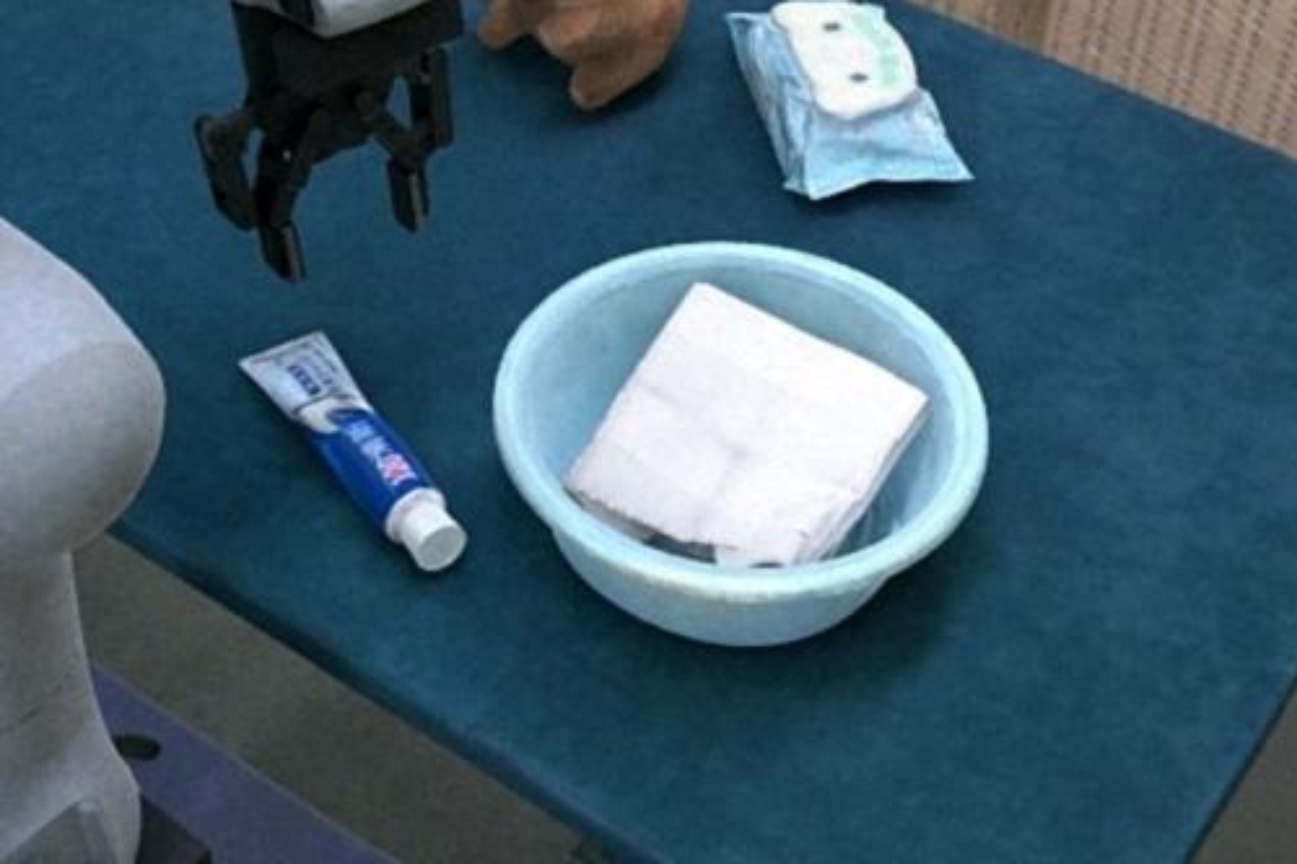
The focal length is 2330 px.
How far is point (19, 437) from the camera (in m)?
0.789
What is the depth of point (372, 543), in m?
1.266
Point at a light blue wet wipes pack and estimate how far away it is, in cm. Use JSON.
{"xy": [828, 97], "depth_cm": 150.2}
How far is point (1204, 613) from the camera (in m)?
1.254
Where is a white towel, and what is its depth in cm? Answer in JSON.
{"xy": [748, 419], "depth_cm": 127.5}
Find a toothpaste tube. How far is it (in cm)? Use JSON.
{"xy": [382, 465], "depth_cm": 126.1}
